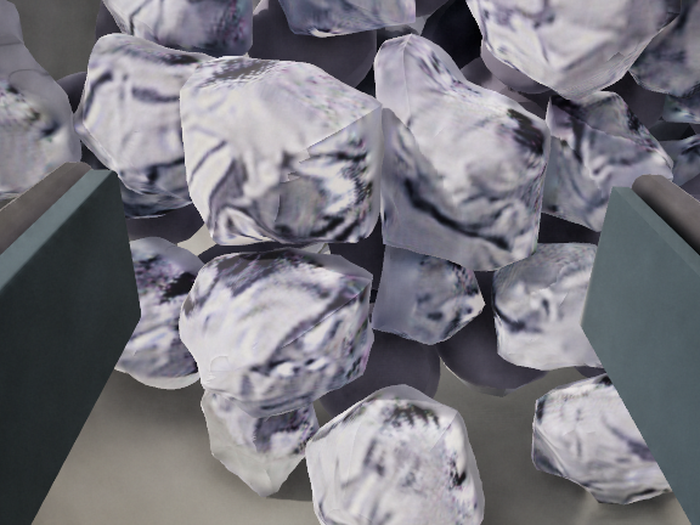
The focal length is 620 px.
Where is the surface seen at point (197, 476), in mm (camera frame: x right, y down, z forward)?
(-39, 55, 158)

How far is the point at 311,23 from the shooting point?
0.163 m

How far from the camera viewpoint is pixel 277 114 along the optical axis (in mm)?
112

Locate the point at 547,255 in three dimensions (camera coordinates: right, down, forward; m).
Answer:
(0.049, -0.002, 0.152)

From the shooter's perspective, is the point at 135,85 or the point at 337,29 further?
the point at 337,29

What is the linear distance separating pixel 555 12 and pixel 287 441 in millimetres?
114

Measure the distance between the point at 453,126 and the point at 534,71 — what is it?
0.025 meters

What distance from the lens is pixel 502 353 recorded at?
0.158 metres

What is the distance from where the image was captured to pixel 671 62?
0.144m

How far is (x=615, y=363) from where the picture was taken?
73 mm

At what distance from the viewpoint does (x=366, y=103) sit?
0.387 ft

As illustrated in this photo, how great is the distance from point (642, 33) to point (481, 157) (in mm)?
37

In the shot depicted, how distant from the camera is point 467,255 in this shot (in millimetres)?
137

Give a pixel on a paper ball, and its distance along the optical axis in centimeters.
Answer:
(265, 156), 11.2 centimeters

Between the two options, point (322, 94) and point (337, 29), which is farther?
point (337, 29)

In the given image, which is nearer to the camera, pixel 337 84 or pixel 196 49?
pixel 337 84

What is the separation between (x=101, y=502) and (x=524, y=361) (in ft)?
0.341

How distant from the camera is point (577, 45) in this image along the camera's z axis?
0.395 ft
